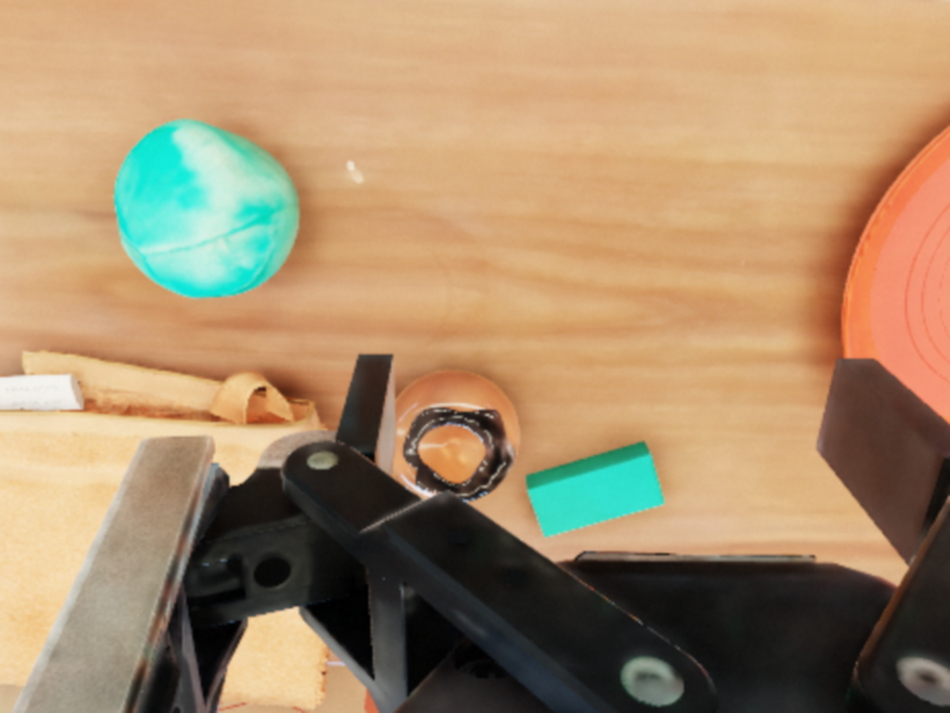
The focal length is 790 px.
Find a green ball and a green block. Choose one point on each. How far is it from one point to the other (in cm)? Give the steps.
Green ball: at (230, 226), depth ~ 27.0 cm
Green block: at (559, 488), depth ~ 37.1 cm
Offset in the image plane ~ 16.5 cm
Depth offset = 37.1 - 27.0 = 10.1 cm
Total distance = sqrt(offset in the image plane**2 + depth offset**2) = sqrt(16.5**2 + 10.1**2) = 19.3 cm
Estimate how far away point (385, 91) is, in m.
0.309
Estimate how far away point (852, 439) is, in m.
0.147
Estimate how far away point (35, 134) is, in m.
0.318
